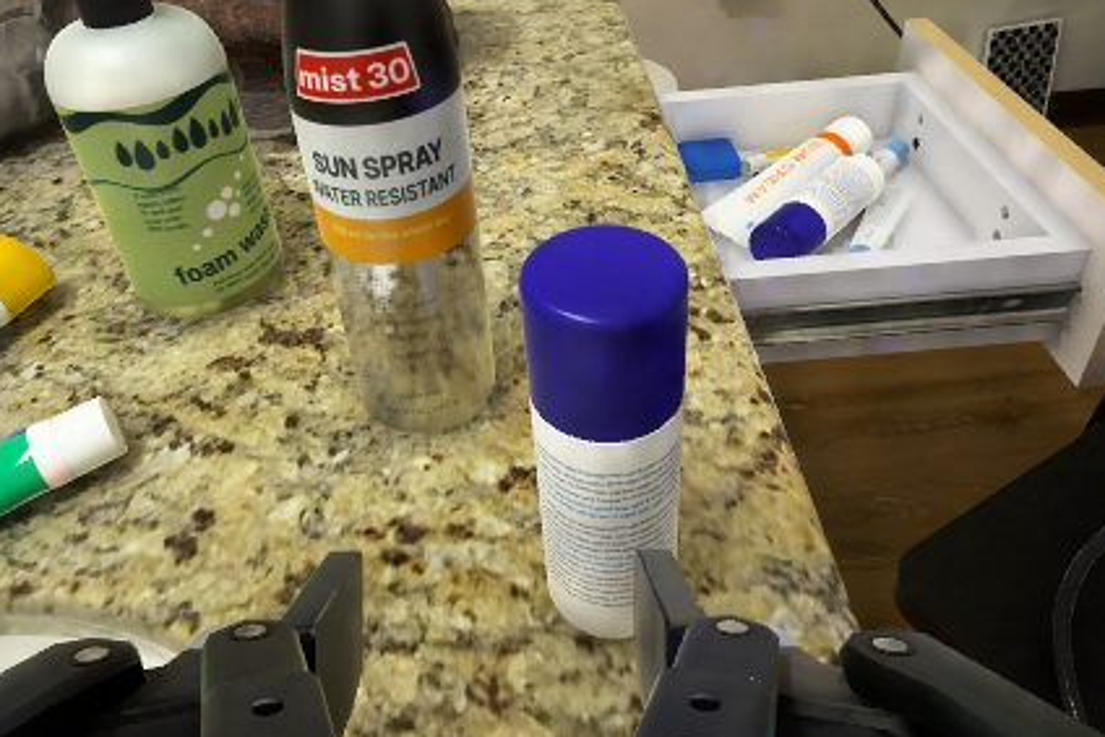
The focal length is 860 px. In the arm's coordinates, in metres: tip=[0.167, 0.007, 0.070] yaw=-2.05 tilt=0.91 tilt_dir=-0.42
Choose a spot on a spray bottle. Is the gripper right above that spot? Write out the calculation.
Spray bottle: pixel (415, 363)
Where the gripper would land: below the image
Error right in the image ~ -0.035 m
Error up in the image ~ 0.122 m
Image right, in the arm's axes = (cos(yaw), sin(yaw)) = (cos(-2.05), sin(-2.05)) = (-0.461, -0.887)
Image up, in the arm's axes = (-sin(yaw), cos(yaw)) = (0.887, -0.461)
Move = error right * image right + error up * image up = -0.035 * (-0.461, -0.887) + 0.122 * (0.887, -0.461) = (0.124, -0.025) m
New position = tip + move = (0.167, 0.007) + (0.124, -0.025) = (0.291, -0.018) m
Distance to move = sqrt(0.124**2 + (-0.025)**2) = 0.126 m
Lined up (within 0.02 m)? 0.126 >= 0.02, so no
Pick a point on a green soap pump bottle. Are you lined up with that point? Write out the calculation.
Green soap pump bottle: pixel (147, 167)
Where the gripper would land: below the image
Error right in the image ~ -0.140 m
Error up in the image ~ 0.196 m
Image right, in the arm's axes = (cos(yaw), sin(yaw)) = (cos(-2.05), sin(-2.05)) = (-0.461, -0.887)
Image up, in the arm's axes = (-sin(yaw), cos(yaw)) = (0.887, -0.461)
Move = error right * image right + error up * image up = -0.140 * (-0.461, -0.887) + 0.196 * (0.887, -0.461) = (0.238, 0.034) m
New position = tip + move = (0.167, 0.007) + (0.238, 0.034) = (0.405, 0.041) m
Distance to move = sqrt(0.238**2 + 0.034**2) = 0.240 m
Lined up (within 0.02 m)? 0.240 >= 0.02, so no
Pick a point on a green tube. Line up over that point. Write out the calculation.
Green tube: pixel (29, 459)
Where the gripper would land: below the image
Error right in the image ~ -0.167 m
Error up in the image ~ 0.103 m
Image right, in the arm's axes = (cos(yaw), sin(yaw)) = (cos(-2.05), sin(-2.05)) = (-0.461, -0.887)
Image up, in the arm's axes = (-sin(yaw), cos(yaw)) = (0.887, -0.461)
Move = error right * image right + error up * image up = -0.167 * (-0.461, -0.887) + 0.103 * (0.887, -0.461) = (0.168, 0.101) m
New position = tip + move = (0.167, 0.007) + (0.168, 0.101) = (0.335, 0.108) m
Distance to move = sqrt(0.168**2 + 0.101**2) = 0.196 m
Lined up already (within 0.02 m)? 0.196 >= 0.02, so no
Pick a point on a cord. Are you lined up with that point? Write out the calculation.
Cord: pixel (1064, 618)
Where the gripper would land: below the image
Error right in the image ~ 0.202 m
Error up in the image ~ 0.094 m
Image right, in the arm's axes = (cos(yaw), sin(yaw)) = (cos(-2.05), sin(-2.05)) = (-0.461, -0.887)
Image up, in the arm's axes = (-sin(yaw), cos(yaw)) = (0.887, -0.461)
Move = error right * image right + error up * image up = 0.202 * (-0.461, -0.887) + 0.094 * (0.887, -0.461) = (-0.010, -0.223) m
New position = tip + move = (0.167, 0.007) + (-0.010, -0.223) = (0.157, -0.216) m
Distance to move = sqrt((-0.010)**2 + (-0.223)**2) = 0.223 m
Lined up (within 0.02 m)? 0.223 >= 0.02, so no
